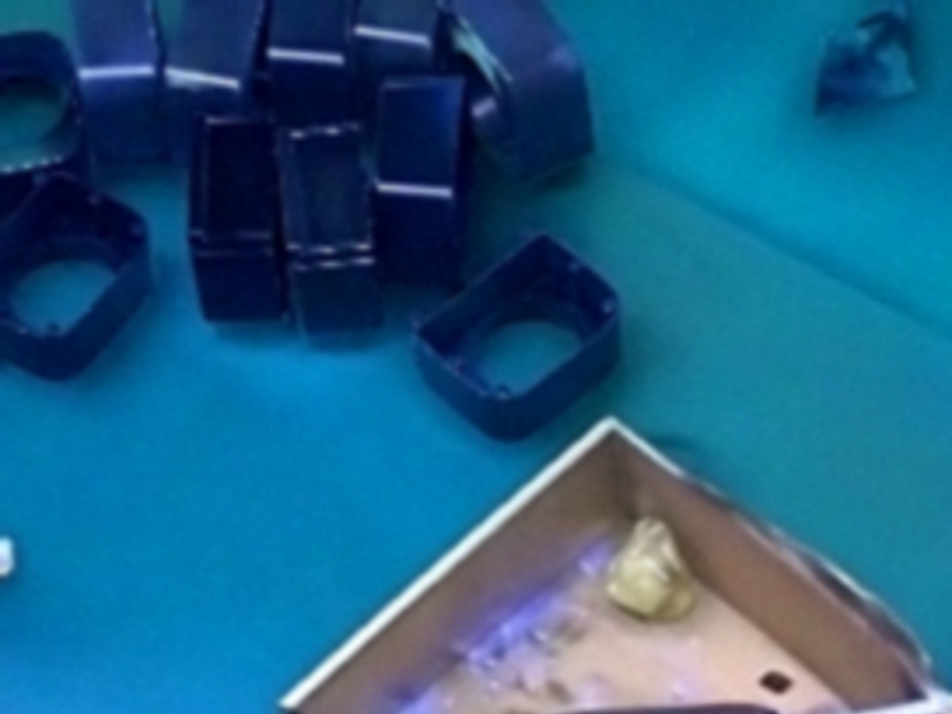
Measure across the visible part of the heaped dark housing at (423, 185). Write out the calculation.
True size: about 9.0 cm
Endpoints: (423, 77), (423, 286)
Size in pixels = 286 - 77 = 209 px
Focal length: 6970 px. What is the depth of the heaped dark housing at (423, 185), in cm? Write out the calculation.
Depth = focal length * true size / size in pixels = 6970 * 9.0 / 209 = 300.1 cm
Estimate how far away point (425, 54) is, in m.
3.02
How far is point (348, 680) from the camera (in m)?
2.85
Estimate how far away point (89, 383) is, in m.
3.00
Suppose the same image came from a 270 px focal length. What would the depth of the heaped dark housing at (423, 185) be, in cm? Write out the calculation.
Depth = focal length * true size / size in pixels = 270 * 9.0 / 209 = 11.6 cm
